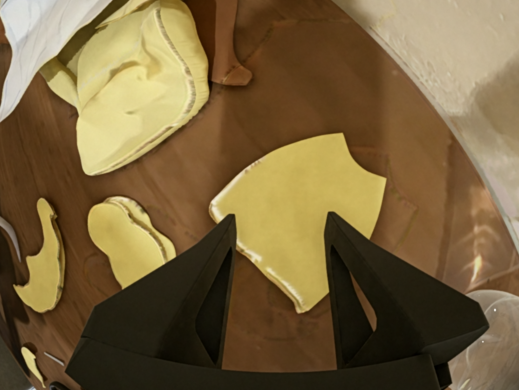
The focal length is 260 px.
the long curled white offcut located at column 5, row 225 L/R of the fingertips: left
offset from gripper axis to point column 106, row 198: 13.2 cm left, then 2.7 cm down
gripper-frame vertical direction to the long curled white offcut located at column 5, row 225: down
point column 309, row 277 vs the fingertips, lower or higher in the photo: lower
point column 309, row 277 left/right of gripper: right
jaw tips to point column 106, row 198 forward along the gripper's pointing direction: 4.9 cm
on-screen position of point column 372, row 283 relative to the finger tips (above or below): below
